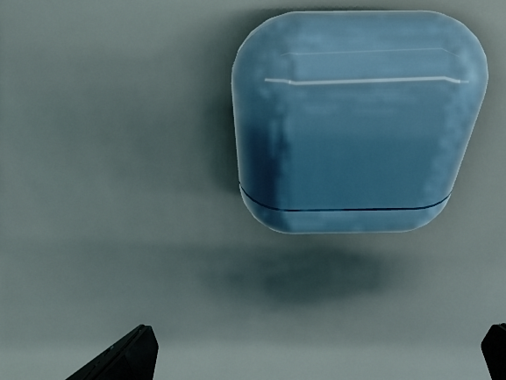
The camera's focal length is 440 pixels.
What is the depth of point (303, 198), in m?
0.084
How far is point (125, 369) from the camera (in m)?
0.094
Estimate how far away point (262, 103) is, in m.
0.072
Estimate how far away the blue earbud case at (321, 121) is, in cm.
7.5
